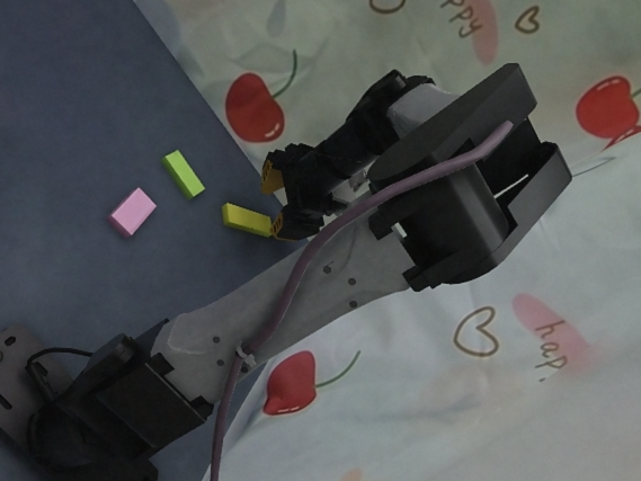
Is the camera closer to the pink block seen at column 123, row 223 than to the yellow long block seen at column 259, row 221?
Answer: yes
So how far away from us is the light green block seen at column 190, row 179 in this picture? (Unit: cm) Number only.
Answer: 69.0
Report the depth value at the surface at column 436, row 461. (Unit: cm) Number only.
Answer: 43.4
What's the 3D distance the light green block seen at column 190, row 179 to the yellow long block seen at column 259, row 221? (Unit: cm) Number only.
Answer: 13.2
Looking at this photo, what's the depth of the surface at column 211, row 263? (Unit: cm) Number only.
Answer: 67.9
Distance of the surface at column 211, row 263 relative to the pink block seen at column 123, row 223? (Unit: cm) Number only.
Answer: 14.0
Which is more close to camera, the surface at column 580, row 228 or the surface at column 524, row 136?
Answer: surface at column 524, row 136
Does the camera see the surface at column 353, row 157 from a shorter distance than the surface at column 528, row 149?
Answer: no
